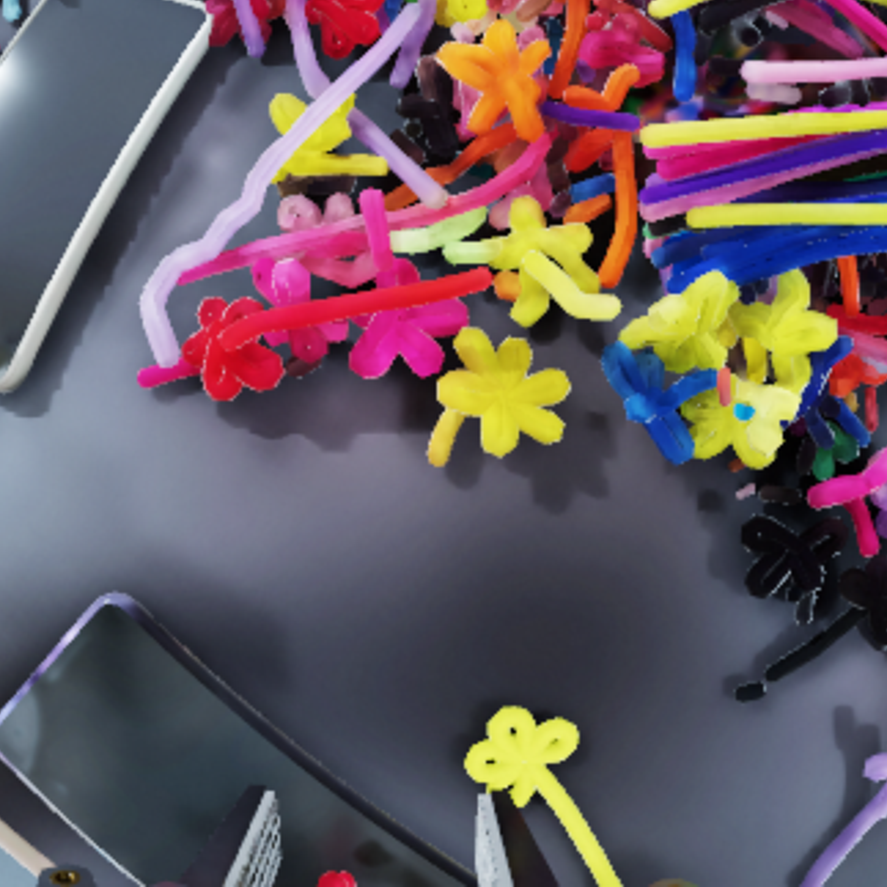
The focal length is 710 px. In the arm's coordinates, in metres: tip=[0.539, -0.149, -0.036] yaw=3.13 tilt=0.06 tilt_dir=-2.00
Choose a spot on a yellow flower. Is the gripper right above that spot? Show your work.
Yellow flower: at (509, 391)
Spot straight below the gripper: (380, 760)
Offset right in the image ≈ 0.037 m
Offset up in the image ≈ 0.118 m
Image right, in the arm's axes = (cos(yaw), sin(yaw)) = (cos(3.13), sin(3.13)) = (-1.000, 0.012)
Image up, in the arm's axes = (-sin(yaw), cos(yaw)) = (-0.012, -1.000)
Move = offset right × image right + offset up × image up = 0.037 × (-1.000, 0.012) + 0.118 × (-0.012, -1.000) = (-0.038, -0.118) m
New position = tip + move = (0.539, -0.149) + (-0.038, -0.118) = (0.501, -0.267) m
Length of the move = √((-0.038)² + (-0.118)²) = 0.124 m
Lined up (within 0.02 m)? 0.124 ≥ 0.02, so no
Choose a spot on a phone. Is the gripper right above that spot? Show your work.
Phone: at (91, 83)
Spot straight below the gripper: (380, 760)
Offset right in the image ≈ -0.111 m
Offset up in the image ≈ 0.234 m
Image right, in the arm's axes = (cos(yaw), sin(yaw)) = (cos(3.13), sin(3.13)) = (-1.000, 0.012)
Image up, in the arm's axes = (-sin(yaw), cos(yaw)) = (-0.012, -1.000)
Move = offset right × image right + offset up × image up = -0.111 × (-1.000, 0.012) + 0.234 × (-0.012, -1.000) = (0.108, -0.235) m
New position = tip + move = (0.539, -0.149) + (0.108, -0.235) = (0.647, -0.384) m
Length of the move = √(0.108² + (-0.235)²) = 0.259 m
Lined up (within 0.02 m)? 0.259 ≥ 0.02, so no
